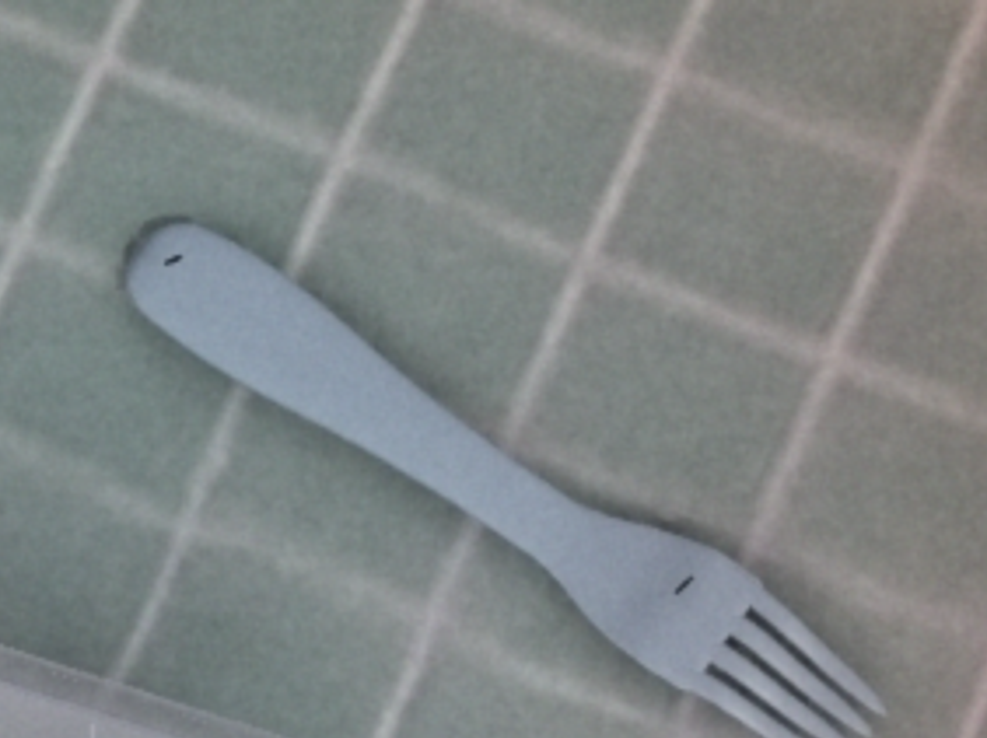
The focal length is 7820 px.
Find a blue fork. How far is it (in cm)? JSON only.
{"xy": [645, 578], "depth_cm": 139.0}
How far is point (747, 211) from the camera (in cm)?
141.6
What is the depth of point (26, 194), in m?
1.42
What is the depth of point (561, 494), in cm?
139.8
